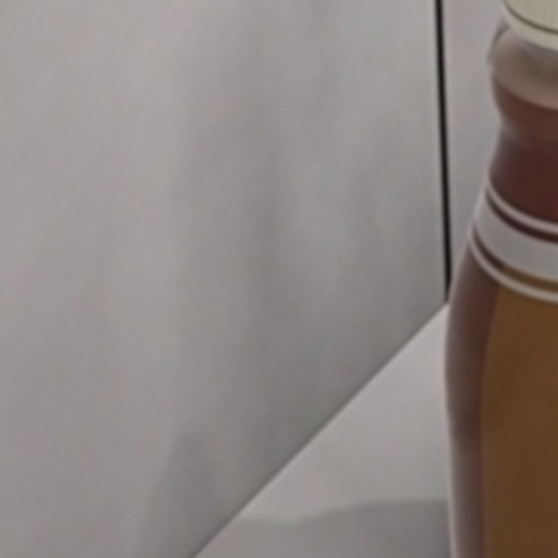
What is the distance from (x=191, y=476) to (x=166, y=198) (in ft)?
0.242

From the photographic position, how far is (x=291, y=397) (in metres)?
0.692

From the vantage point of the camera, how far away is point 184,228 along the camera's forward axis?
63.2 centimetres

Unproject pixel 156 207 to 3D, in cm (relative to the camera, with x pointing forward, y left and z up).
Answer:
(62.0, 2.5, 1.4)

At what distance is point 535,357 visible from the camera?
58.6 centimetres

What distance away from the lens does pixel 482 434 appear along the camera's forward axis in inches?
23.78

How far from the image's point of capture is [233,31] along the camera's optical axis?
2.047ft

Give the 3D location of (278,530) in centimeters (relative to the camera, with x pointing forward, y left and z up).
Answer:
(68.0, 0.0, -5.6)

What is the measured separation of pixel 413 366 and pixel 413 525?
0.186ft

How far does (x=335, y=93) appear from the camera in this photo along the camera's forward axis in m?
0.667

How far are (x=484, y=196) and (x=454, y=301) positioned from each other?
0.025 metres

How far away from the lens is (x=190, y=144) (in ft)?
2.046

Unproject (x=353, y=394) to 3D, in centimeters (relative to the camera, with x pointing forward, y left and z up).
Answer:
(71.8, -1.7, -2.7)

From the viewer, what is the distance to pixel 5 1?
0.556m

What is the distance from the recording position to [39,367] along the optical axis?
602 mm

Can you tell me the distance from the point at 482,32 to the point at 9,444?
0.580 feet
